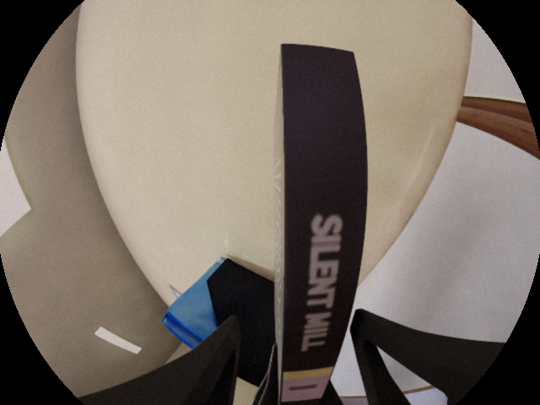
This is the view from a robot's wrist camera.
| distance camera to the spot at pixel (201, 317) | 351 mm. |
| the spot at pixel (266, 351) camera range | 319 mm. |
| the spot at pixel (266, 351) up/down from approach axis (gripper frame) | Down: 300 mm. |
| claw alignment to the spot at pixel (177, 328) | Left: 214 mm, then down: 256 mm. |
| L/R of the spot at pixel (266, 351) w.r.t. gripper | Left. |
